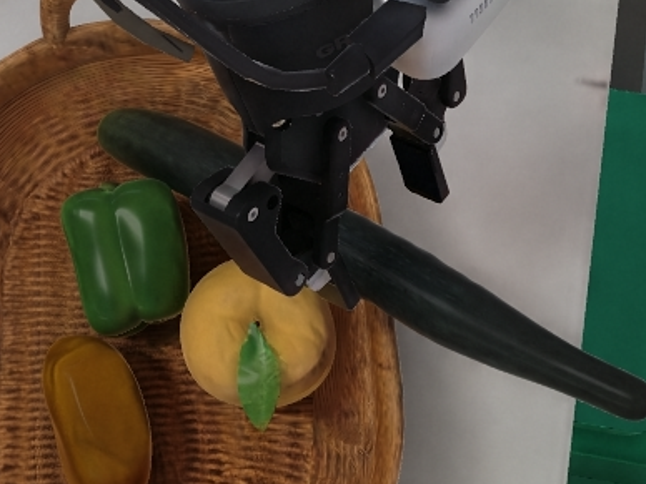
The vector from the spot at (340, 449) to the green bell pepper seen at (120, 261) has a length of six inches.
From the viewpoint of this photo, the green bell pepper seen at (120, 261) is twenty-one inches away.
In this image, the depth of the spot at (347, 315) is roughly twenty-two inches.
In this image, the depth of the spot at (515, 125) is roughly twenty-four inches.
Measured from the camera, the farther of the spot at (193, 301) and the dark green cucumber seen at (575, 375) is the spot at (193, 301).
